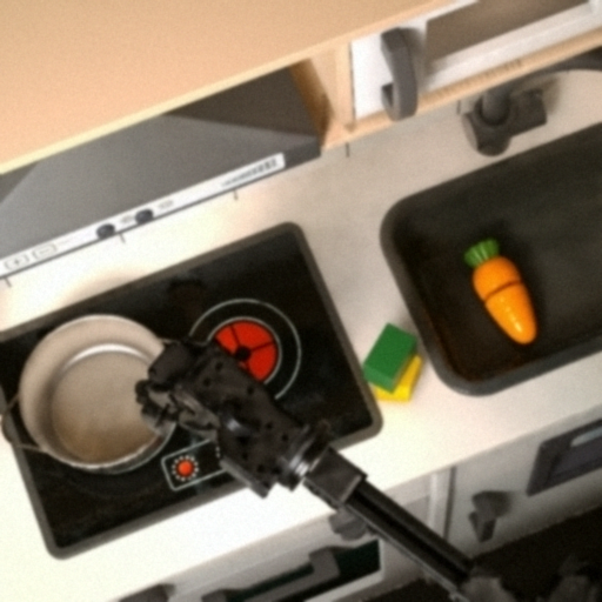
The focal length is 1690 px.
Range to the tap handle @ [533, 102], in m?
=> 1.36 metres.
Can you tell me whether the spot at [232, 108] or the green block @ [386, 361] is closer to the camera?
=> The spot at [232, 108].
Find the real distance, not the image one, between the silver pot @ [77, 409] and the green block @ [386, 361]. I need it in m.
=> 0.26 metres.
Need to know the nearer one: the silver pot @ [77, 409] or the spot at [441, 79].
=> The spot at [441, 79].
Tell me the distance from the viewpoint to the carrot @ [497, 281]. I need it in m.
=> 1.39 metres.
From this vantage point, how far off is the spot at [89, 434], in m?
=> 1.33 metres.
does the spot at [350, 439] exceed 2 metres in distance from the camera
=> Nope.
